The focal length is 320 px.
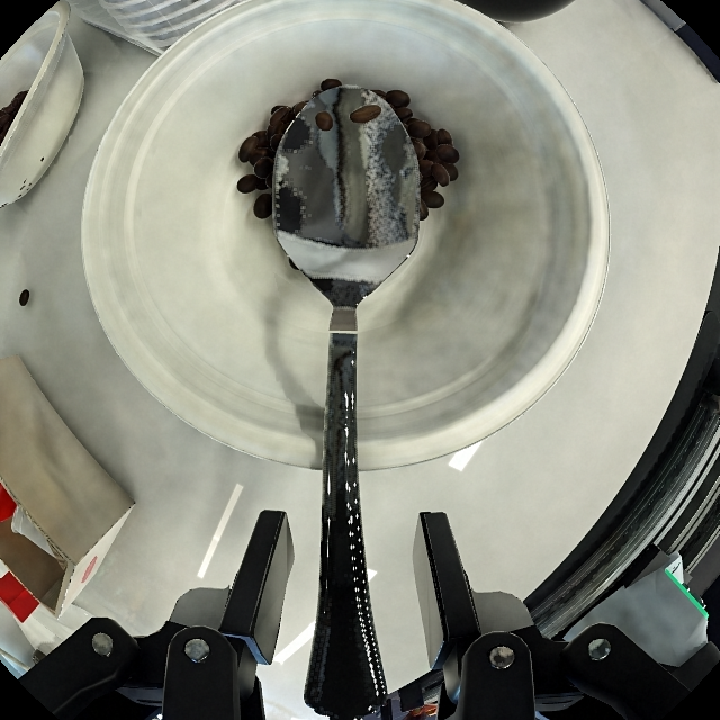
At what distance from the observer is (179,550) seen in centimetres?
15.3

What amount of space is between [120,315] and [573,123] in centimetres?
14.1

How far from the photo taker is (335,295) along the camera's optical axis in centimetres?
9.0

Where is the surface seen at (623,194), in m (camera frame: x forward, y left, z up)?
(0.116, -0.141, 0.089)

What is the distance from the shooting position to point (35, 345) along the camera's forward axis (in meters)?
0.127

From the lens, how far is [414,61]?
0.260 ft

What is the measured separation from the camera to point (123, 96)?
10.1cm

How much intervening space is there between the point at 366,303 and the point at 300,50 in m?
0.103

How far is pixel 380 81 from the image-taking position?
3.63 inches

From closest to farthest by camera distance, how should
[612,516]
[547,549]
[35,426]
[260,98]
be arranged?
1. [260,98]
2. [35,426]
3. [547,549]
4. [612,516]

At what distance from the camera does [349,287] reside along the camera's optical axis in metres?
0.091

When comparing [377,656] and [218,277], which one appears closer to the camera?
[377,656]

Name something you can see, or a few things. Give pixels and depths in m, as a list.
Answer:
- silver spoon (334, 218): 0.099 m

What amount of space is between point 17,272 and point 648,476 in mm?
511

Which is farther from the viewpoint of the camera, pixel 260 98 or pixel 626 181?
pixel 626 181

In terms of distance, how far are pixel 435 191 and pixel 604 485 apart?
0.625 feet

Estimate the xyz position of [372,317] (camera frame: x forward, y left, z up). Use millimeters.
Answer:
(126, -5, 16)

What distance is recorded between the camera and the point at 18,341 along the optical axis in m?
0.127
